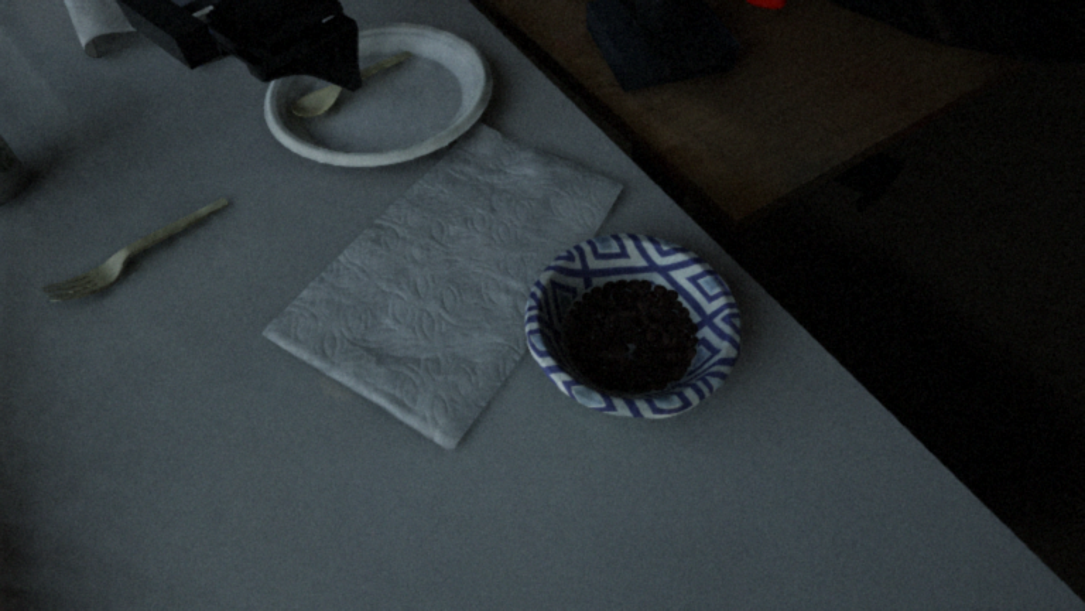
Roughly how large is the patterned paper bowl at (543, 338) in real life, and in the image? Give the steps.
True size: about 14.9 cm
Edge pixels: (525, 313), (743, 337)
Size in pixels = sqrt((743 - 525)^2 + (337 - 313)^2) = 219 px
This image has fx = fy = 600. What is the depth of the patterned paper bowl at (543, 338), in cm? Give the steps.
Distance from the camera = focal length * true size / size in pixels = 600 * 14.9 / 219 = 40.8 cm
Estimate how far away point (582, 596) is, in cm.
35.2
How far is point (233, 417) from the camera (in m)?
0.419
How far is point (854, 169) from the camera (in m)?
1.540
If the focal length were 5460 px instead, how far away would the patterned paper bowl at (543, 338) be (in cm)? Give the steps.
Distance from the camera = focal length * true size / size in pixels = 5460 * 14.9 / 219 = 371.5 cm
